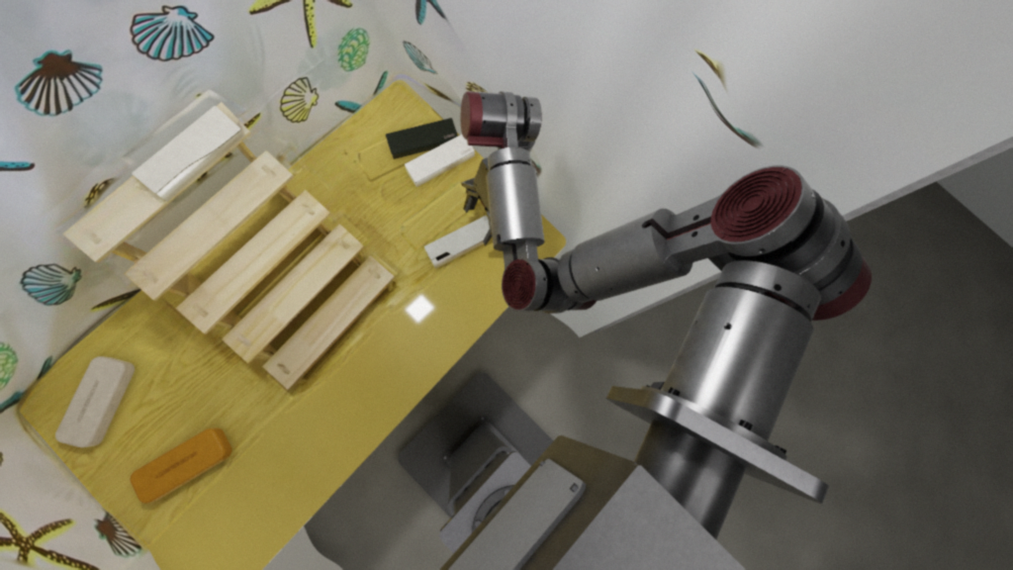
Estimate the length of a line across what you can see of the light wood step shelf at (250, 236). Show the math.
Real span ≈ 28.3 cm
Endpoints: (177, 310), (293, 194)
Apparent span = √((293 − 177)² + (310 − 194)²) = 164 px
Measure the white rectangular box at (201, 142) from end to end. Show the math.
Real span ≈ 15.9 cm
Endpoints: (149, 187), (230, 119)
Apparent span = √((230 − 149)² + (187 − 119)²) = 106 px
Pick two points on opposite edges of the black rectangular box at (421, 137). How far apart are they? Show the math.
Real span ≈ 15.9 cm
Endpoints: (388, 146), (455, 130)
Apparent span = √((455 − 388)² + (146 − 130)²) = 69 px
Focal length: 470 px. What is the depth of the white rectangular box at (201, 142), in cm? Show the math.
Distance = focal length × real span ÷ apparent span = 470 × 15.9 ÷ 106 = 70.5 cm
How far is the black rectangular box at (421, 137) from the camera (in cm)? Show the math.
Distance = focal length × real span ÷ apparent span = 470 × 15.9 ÷ 69 = 108.3 cm
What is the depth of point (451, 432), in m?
1.631
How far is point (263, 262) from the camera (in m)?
0.849
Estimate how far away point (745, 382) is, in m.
0.417
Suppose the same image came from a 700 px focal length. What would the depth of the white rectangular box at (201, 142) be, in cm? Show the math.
Distance = focal length × real span ÷ apparent span = 700 × 15.9 ÷ 106 = 105.0 cm
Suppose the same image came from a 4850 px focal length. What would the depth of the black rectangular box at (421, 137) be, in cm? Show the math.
Distance = focal length × real span ÷ apparent span = 4850 × 15.9 ÷ 69 = 1117.6 cm
